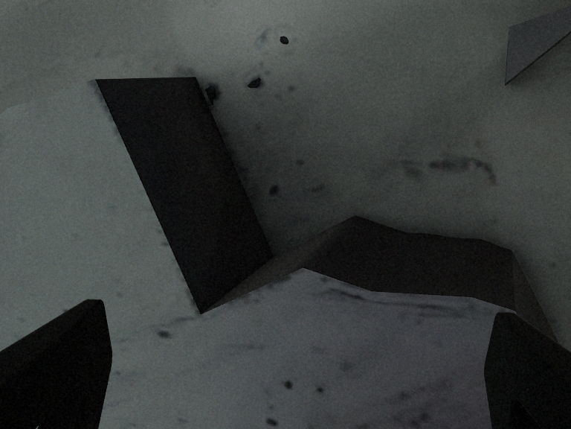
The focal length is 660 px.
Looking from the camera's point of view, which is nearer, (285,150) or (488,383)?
(488,383)

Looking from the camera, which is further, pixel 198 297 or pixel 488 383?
pixel 198 297

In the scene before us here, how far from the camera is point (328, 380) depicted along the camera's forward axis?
1.345ft

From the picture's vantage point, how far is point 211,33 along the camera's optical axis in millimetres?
539

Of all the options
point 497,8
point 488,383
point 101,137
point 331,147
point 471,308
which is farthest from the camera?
point 331,147

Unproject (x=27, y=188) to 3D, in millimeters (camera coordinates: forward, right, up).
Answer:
(451, -175, 18)

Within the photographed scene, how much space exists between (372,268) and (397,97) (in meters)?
0.148

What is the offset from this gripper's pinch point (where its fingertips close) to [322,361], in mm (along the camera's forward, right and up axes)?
(291, 21, -69)

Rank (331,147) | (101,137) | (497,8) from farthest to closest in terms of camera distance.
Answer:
(331,147), (497,8), (101,137)

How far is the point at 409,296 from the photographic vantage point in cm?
38.4

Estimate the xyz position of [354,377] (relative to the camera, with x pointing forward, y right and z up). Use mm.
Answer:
(404, 42, -99)

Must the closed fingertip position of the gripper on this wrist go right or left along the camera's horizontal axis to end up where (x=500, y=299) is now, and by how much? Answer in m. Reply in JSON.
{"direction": "right", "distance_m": 0.121}

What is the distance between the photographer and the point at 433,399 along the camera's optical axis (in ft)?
1.285

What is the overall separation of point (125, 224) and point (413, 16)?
10.11 inches

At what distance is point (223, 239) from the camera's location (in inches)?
19.38

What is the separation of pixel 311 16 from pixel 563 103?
196mm

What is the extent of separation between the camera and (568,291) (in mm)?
495

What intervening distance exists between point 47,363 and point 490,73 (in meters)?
0.447

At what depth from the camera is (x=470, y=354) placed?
380 mm

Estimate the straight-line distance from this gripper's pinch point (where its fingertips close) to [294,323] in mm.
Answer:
296

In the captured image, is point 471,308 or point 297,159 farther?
point 297,159

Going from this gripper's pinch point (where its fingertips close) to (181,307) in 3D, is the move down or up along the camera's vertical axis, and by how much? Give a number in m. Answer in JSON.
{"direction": "down", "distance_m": 0.040}

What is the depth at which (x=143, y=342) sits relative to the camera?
446 mm

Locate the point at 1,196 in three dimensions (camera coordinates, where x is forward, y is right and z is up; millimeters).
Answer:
(458, -196, 13)

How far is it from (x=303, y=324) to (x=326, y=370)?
0.104ft

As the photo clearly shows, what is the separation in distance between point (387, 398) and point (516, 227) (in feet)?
0.586

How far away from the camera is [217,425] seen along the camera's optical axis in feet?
1.447
